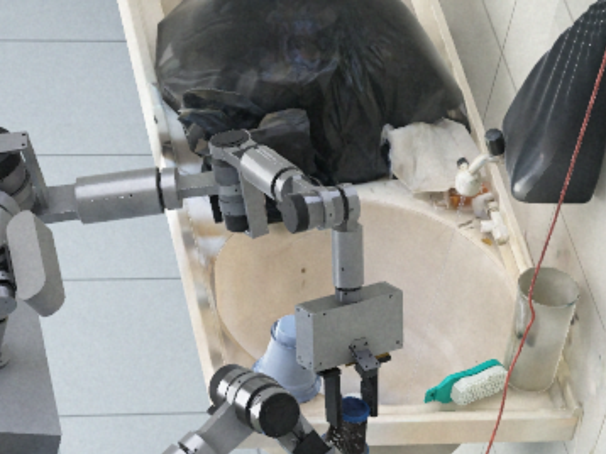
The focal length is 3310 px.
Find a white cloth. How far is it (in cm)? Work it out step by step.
Pixel: (430, 170)
Edge pixels: (391, 160), (478, 149)
Size in the image = √((478 − 391)² + (160 − 149)²) = 88 px
Real size ≈ 13.8 cm
Depth = focal length × real size / size in the image = 3310 × 13.8 / 88 = 519.1 cm
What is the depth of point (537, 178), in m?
4.624
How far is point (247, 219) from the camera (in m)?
4.532
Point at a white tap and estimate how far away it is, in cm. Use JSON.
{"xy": [469, 175], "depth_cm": 475.4}
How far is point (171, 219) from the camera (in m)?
4.983
